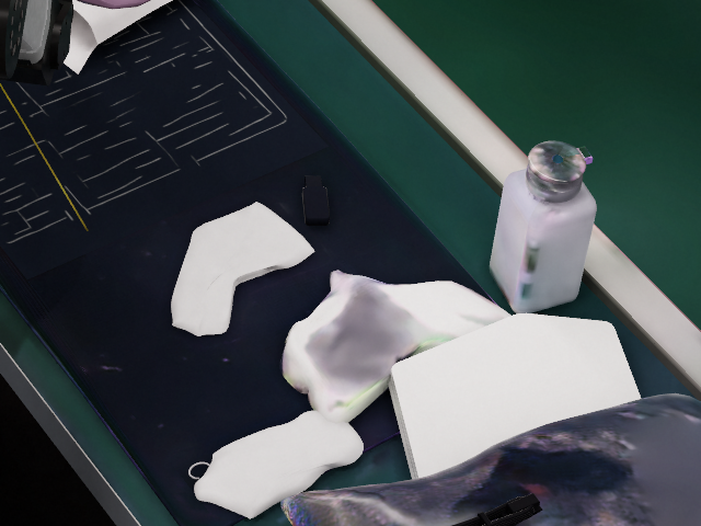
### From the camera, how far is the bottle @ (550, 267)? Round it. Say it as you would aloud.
six feet

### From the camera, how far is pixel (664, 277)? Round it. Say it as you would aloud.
six feet

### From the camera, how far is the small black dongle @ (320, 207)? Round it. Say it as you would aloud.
six feet

